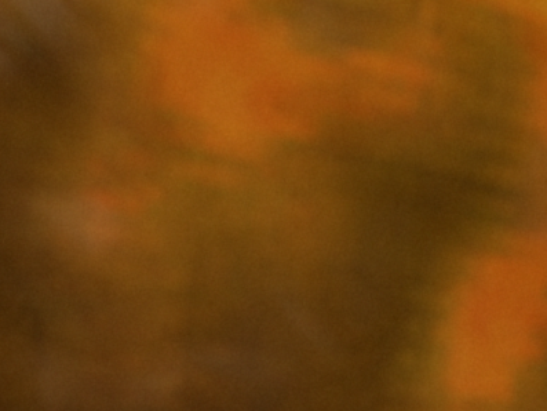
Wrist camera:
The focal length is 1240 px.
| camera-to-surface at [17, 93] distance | 0.07 m. |
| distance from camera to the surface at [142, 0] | 0.07 m. |
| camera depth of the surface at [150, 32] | 0.07 m. |
